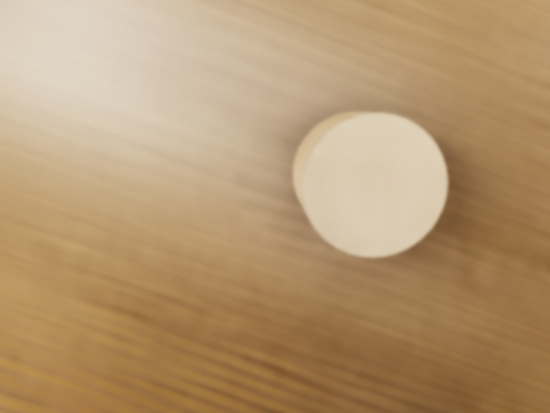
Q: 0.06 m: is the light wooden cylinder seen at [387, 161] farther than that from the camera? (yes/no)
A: yes
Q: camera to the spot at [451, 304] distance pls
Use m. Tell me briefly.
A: 0.168 m or so.
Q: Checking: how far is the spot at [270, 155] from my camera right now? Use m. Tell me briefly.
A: Its depth is about 0.161 m.
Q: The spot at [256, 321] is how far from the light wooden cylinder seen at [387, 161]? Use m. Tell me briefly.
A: The distance is about 0.058 m.
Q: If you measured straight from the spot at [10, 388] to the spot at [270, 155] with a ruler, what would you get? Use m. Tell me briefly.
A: They're about 0.087 m apart.
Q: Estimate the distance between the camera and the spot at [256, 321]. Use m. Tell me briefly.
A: 0.167 m or so.
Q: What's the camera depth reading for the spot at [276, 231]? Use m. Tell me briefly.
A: About 0.163 m.
